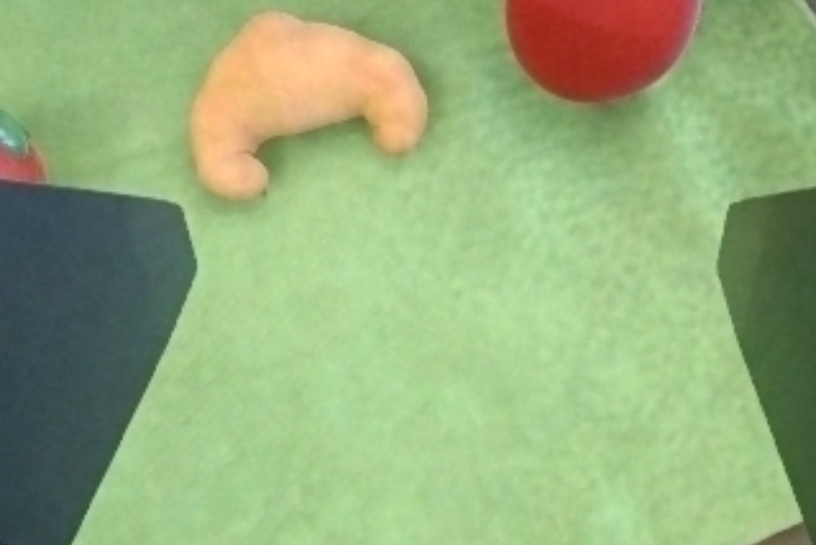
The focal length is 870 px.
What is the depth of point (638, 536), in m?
0.208
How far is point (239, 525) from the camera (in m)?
0.209
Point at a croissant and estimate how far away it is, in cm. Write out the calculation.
Position in the image: (274, 93)
Edges: (191, 124), (408, 63)
Size in the image = √((408 - 191)² + (124 - 63)²) = 225 px
Real size ≈ 5.8 cm
Depth = focal length × real size / size in the image = 870 × 5.8 / 225 = 22.4 cm
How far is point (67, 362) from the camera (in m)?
0.085
